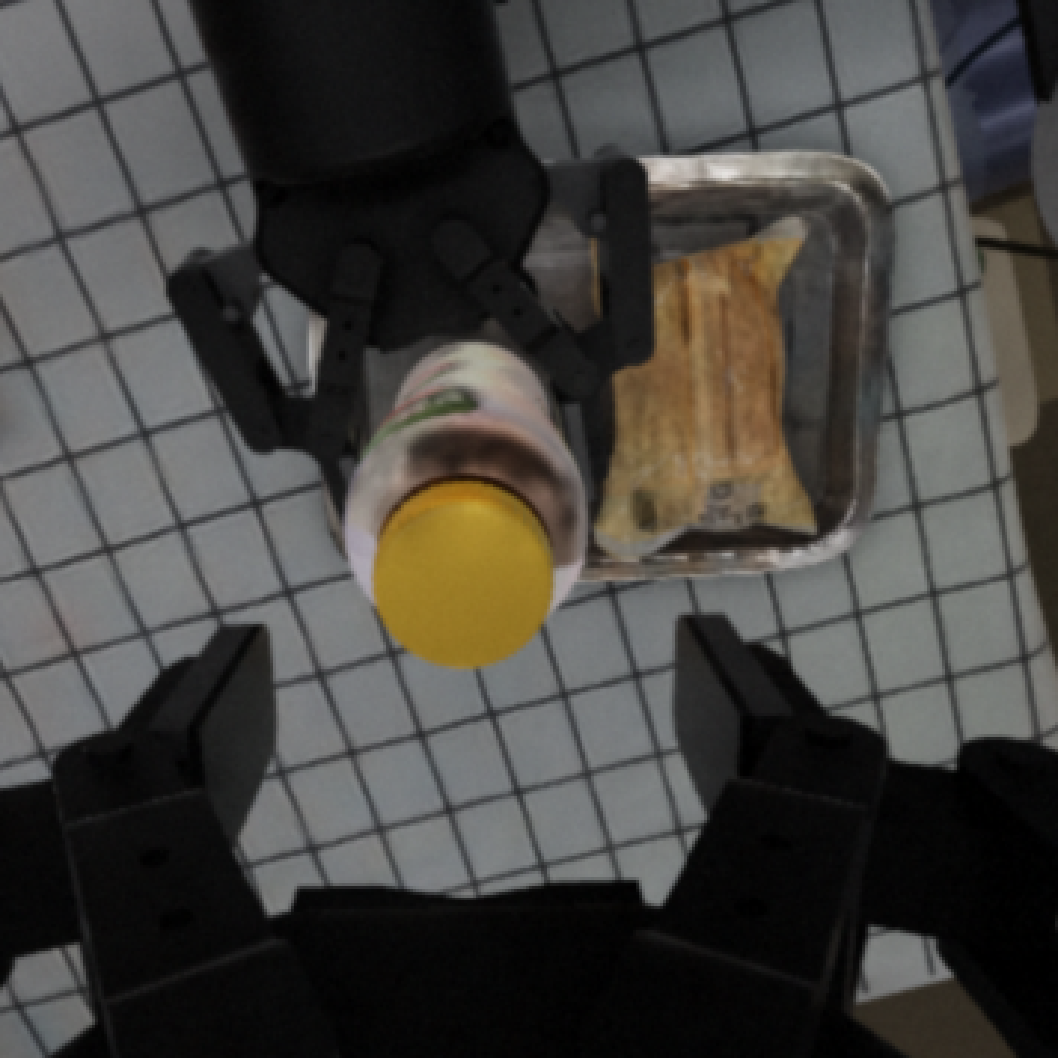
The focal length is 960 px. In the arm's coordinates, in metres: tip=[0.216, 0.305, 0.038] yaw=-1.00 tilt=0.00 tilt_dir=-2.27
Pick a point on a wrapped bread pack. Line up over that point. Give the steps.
Wrapped bread pack: at (723, 355)
Where the gripper would land: (474, 572)
Gap right in the image ~ 0.106 m
Gap up in the image ~ 0.019 m
Image right, in the arm's axes = (cos(yaw), sin(yaw)) = (cos(-1.00), sin(-1.00)) = (0.540, -0.841)
Image up, in the arm's axes = (-sin(yaw), cos(yaw)) = (0.841, 0.540)
Move = gap right * image right + gap up * image up = 0.106 * (0.540, -0.841) + 0.019 * (0.841, 0.540) = (0.073, -0.079) m
Goal = tip + move = (0.216, 0.305) + (0.073, -0.079) = (0.289, 0.226) m
Length of the move = sqrt(0.073**2 + (-0.079)**2) = 0.108 m
Lined up before the move (within 0.02 m)? 0.108 >= 0.02, so no
